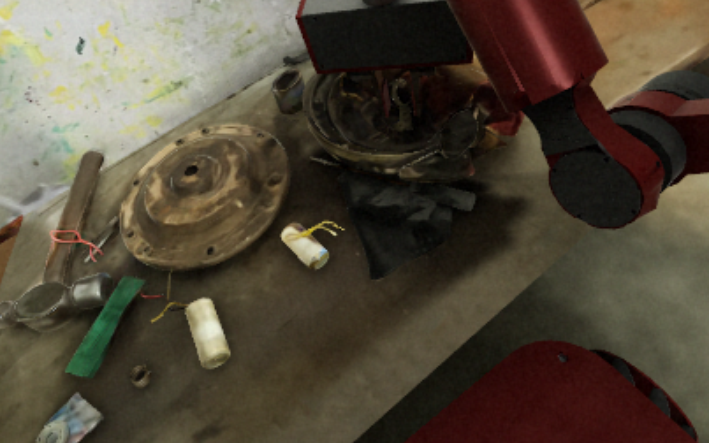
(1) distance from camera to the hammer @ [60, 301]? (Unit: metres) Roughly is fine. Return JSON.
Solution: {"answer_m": 0.48}
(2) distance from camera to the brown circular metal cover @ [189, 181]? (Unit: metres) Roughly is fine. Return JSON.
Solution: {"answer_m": 0.51}
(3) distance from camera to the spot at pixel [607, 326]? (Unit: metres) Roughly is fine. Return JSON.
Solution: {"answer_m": 0.90}
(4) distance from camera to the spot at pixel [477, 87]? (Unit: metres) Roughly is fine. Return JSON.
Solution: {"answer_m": 0.50}
